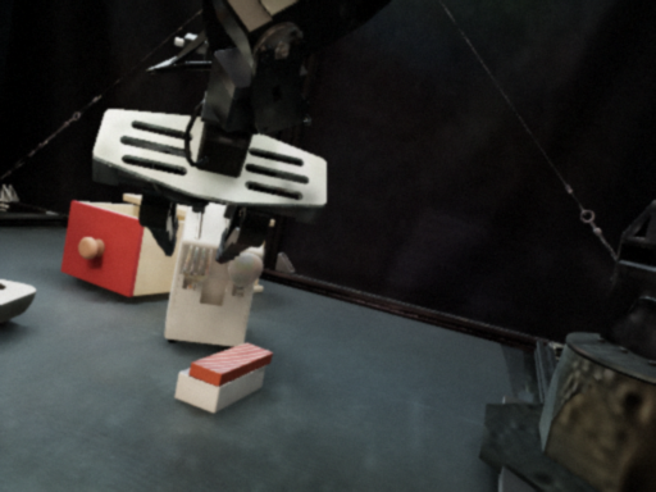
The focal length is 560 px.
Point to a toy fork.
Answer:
[192, 281]

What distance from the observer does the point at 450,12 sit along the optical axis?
2.711ft

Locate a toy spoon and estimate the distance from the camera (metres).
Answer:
[251,264], 0.491 metres

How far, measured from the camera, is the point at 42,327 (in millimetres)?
494

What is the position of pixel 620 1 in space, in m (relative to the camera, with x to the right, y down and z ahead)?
(0.398, -0.331, 0.756)

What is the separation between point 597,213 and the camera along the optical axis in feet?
2.544

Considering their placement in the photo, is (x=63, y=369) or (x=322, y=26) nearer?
(x=322, y=26)

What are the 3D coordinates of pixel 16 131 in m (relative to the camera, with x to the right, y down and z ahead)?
(-0.606, -0.223, 1.080)

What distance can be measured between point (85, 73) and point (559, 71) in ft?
2.697

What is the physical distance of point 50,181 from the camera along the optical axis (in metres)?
1.073

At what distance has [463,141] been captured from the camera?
2.718 feet

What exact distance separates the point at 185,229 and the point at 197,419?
0.587ft

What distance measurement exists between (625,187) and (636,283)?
44.8cm

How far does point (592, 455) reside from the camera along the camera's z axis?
0.334 meters

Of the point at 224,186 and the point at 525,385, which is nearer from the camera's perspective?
the point at 224,186

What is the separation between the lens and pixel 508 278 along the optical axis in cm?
81.6

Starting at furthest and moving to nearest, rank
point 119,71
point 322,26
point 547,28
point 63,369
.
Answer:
1. point 119,71
2. point 547,28
3. point 63,369
4. point 322,26

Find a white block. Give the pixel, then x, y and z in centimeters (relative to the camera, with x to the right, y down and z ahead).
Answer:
(201, 397), at (-9.0, 10.8, 39.5)

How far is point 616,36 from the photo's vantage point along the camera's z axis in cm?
75.9

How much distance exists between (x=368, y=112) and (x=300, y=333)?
15.71 inches
